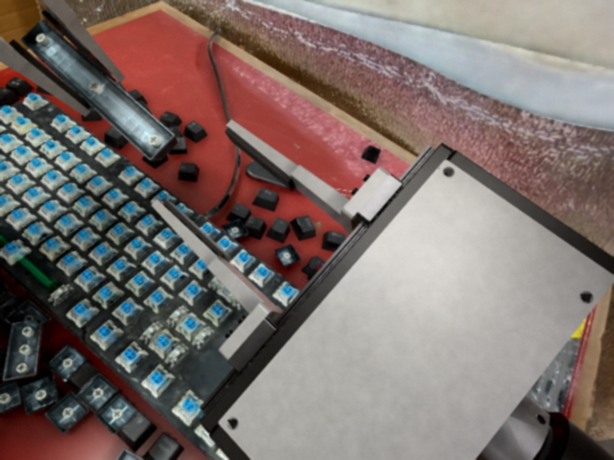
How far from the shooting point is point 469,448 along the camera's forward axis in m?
0.142

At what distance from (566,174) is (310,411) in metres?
0.390

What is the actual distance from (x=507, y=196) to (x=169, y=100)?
386 mm

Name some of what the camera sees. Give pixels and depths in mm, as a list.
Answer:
- upturned spacebar keycap (92, 91): 222 mm
- black cable (213, 37): 494 mm

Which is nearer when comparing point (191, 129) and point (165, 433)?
point (165, 433)

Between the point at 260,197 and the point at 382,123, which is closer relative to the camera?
the point at 260,197

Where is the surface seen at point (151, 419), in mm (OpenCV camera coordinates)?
(-102, 123, 262)

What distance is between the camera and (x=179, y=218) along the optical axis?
19.7 centimetres

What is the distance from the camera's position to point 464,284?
0.510ft

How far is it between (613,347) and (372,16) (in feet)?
1.456

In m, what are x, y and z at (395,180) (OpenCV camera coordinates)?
(0.038, -0.021, 0.173)

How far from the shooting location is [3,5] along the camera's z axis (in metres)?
0.646

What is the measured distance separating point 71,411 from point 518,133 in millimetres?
451

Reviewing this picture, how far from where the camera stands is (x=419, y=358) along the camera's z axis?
0.497 feet

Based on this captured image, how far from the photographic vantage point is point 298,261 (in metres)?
0.355

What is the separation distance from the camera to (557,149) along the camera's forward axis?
1.311ft

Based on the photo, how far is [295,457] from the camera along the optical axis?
0.149 m

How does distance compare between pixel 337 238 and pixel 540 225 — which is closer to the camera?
pixel 540 225
